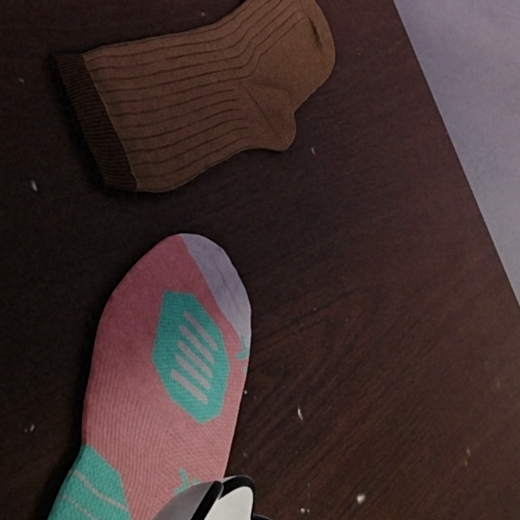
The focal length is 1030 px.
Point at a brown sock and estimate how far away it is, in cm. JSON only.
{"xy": [179, 111], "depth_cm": 57.0}
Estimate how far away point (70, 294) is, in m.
0.463
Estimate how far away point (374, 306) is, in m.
0.696
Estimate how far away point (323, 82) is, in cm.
73.1
